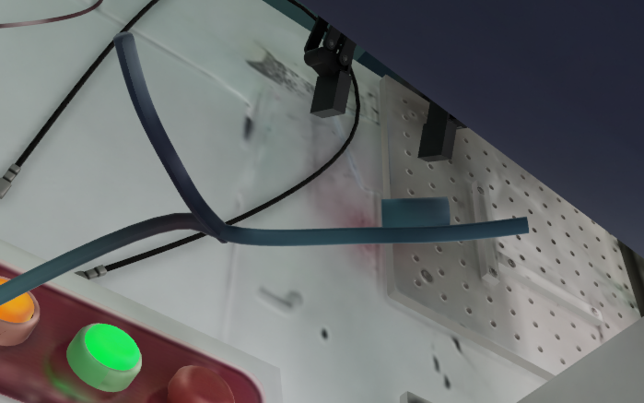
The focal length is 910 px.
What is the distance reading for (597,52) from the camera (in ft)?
1.08

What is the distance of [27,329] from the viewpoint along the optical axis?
38.6 cm

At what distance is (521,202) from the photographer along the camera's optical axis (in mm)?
857

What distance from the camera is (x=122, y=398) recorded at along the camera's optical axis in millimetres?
402

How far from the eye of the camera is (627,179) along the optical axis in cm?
37.6

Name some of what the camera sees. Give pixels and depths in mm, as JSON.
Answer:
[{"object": "green button", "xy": [127, 353], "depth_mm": 408}, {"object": "red push button", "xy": [199, 394], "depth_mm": 411}]

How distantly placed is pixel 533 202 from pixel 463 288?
207 mm

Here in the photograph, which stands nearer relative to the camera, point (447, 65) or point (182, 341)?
point (447, 65)

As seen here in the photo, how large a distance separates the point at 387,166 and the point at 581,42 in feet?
1.40

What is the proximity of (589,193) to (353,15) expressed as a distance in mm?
134

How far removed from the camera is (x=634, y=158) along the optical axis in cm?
36.2

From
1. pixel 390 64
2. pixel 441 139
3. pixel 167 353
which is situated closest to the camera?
pixel 390 64

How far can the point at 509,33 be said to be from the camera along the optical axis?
327mm

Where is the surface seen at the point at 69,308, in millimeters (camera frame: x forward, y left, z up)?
(429, 117, -50)

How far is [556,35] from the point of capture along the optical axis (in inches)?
12.84

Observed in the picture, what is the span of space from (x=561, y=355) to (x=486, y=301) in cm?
8.1

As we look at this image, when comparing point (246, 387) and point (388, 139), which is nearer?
point (246, 387)

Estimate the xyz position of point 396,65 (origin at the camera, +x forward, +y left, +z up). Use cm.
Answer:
(36.5, -3.0, 5.5)
